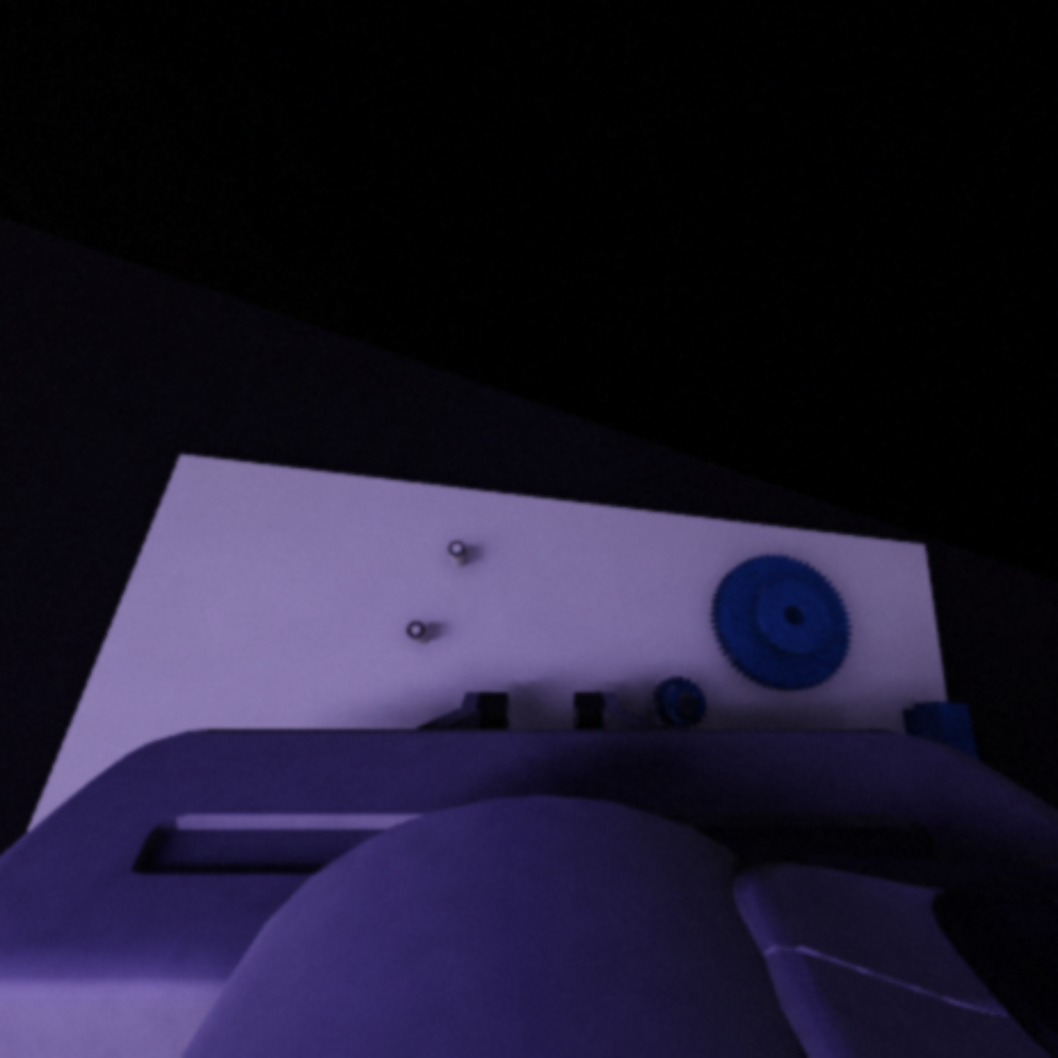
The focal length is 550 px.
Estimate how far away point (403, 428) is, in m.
0.301
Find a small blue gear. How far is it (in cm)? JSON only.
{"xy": [695, 707], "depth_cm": 22.8}
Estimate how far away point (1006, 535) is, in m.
0.857
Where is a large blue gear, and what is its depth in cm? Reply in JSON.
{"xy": [771, 645], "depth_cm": 24.0}
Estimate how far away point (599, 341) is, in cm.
79.2
